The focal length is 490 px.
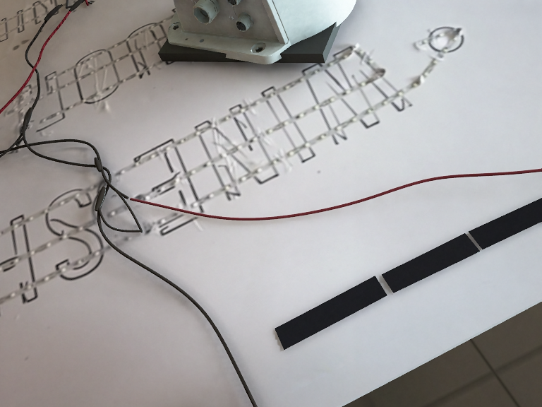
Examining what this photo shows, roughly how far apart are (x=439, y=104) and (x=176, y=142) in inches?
10.43

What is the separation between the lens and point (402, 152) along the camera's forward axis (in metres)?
0.447

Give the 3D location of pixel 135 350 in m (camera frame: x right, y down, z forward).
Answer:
(-0.115, 0.125, 0.413)

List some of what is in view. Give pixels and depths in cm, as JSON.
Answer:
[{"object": "black strip", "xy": [300, 323], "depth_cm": 39.5}]

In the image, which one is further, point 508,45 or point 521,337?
point 521,337

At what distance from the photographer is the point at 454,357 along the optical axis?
47.05 inches

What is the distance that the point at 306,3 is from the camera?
484 mm

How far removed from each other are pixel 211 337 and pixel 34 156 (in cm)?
30.5

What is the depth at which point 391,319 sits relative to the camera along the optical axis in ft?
1.258

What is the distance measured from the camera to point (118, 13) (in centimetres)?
67.1

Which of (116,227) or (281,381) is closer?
(281,381)

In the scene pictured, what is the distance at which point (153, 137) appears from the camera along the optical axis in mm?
519

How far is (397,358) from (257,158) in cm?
22.3

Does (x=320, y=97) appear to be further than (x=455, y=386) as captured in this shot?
No

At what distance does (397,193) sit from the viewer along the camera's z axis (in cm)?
43.0

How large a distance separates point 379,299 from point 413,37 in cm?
27.9

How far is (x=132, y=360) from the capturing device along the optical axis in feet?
1.344

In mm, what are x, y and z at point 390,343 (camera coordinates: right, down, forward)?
(92, 108, 375)
